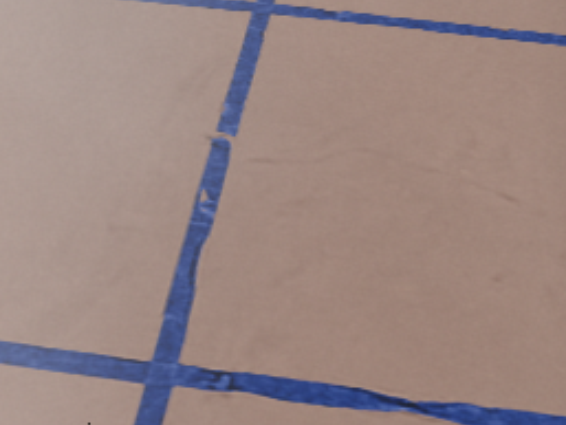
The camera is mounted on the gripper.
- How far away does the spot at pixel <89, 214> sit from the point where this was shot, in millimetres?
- 379mm
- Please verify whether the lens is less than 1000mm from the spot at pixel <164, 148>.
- Yes
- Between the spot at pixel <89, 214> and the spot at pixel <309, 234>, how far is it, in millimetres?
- 94mm
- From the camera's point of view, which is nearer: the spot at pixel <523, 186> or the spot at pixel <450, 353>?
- The spot at pixel <450, 353>
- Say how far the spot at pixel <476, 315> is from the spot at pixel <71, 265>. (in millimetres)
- 164mm
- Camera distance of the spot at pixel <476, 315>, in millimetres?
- 345mm
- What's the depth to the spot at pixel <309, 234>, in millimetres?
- 374mm
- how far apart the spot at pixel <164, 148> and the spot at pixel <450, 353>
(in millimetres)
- 163mm
